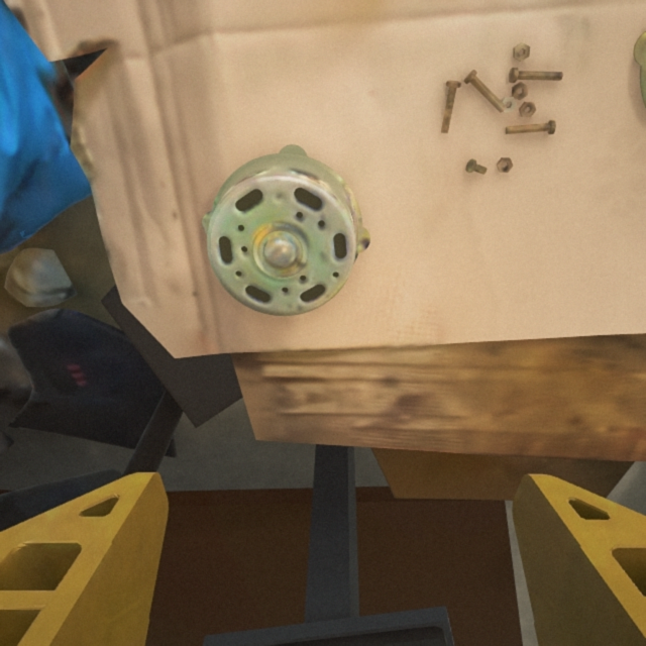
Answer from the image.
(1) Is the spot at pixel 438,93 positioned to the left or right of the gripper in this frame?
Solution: right
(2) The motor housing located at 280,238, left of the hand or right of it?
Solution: left
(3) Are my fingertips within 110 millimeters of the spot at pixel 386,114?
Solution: no
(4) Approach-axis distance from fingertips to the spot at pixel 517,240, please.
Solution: 190 millimeters
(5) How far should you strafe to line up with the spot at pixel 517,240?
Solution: right by 104 millimeters
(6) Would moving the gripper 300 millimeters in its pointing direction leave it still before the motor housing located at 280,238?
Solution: no
